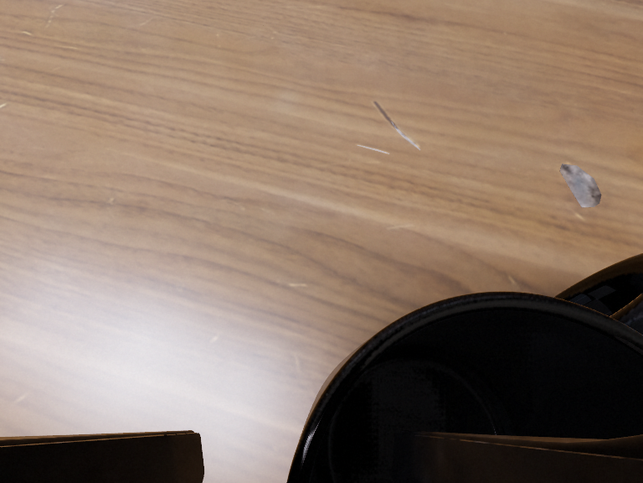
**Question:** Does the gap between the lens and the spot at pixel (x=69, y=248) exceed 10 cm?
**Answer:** yep

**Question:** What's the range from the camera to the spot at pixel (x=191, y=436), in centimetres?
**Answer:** About 7.9 cm.

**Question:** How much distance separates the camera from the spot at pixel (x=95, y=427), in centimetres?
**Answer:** About 17.5 cm from the camera.

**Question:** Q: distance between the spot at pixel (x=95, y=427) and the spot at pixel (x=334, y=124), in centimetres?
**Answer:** About 18.8 cm.

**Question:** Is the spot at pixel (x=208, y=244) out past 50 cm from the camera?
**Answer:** nope

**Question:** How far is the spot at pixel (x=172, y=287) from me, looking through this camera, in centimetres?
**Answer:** Depth: 19.5 cm.

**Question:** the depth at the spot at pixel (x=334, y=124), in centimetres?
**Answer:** 22.4 cm.

